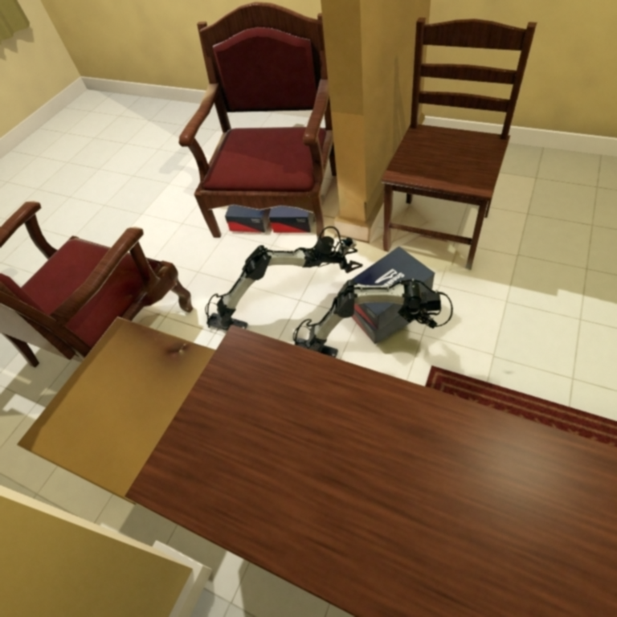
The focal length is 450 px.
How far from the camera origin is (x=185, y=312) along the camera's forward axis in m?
2.234

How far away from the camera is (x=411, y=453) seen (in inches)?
35.13

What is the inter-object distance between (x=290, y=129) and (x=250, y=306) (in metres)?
0.986

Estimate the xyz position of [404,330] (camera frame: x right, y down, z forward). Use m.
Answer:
(0.431, 0.099, 2.011)

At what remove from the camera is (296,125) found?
309.9 cm

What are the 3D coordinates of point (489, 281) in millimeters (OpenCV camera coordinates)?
(853, -127, 2111)

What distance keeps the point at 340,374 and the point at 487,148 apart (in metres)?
1.466

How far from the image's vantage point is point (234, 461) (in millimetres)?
928

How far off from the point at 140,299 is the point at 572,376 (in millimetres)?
1785

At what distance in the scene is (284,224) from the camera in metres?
2.434

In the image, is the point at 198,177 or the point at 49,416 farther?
the point at 198,177

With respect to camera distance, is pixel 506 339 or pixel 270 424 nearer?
pixel 270 424

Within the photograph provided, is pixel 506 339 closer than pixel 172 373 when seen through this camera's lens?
No

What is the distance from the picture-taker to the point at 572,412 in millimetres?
1695

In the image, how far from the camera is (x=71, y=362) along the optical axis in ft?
7.027

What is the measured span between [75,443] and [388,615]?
1.128 meters

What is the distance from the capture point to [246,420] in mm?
979
